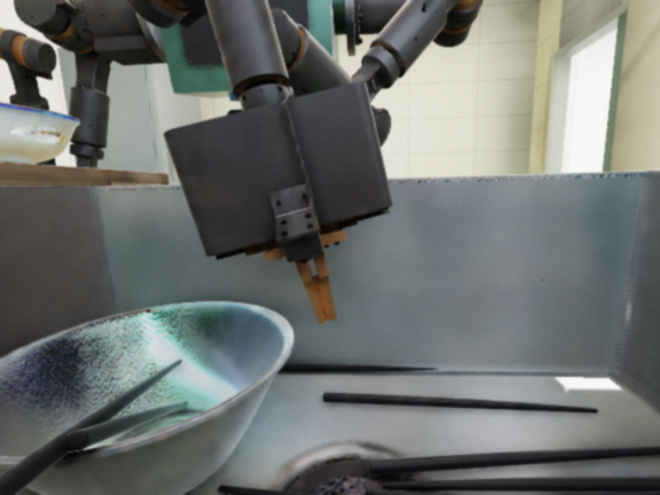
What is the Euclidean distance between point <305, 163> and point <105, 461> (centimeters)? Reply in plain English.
A straight line from point <305, 163> to point <105, 461> would be 19.3 cm long.

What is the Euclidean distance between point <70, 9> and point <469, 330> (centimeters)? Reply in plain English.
A straight line from point <70, 9> to point <469, 330> would be 89.7 cm long.

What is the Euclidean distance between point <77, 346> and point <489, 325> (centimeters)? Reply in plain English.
A straight line from point <77, 346> to point <489, 325> would be 38.6 cm long.

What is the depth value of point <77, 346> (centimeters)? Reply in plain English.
In this image, the depth of point <77, 346> is roughly 29.1 cm.

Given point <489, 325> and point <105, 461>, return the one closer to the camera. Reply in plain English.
Of point <489, 325> and point <105, 461>, the shallower in depth is point <105, 461>.

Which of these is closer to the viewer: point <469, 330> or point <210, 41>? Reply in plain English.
Between point <469, 330> and point <210, 41>, the one more in the foreground is point <469, 330>.

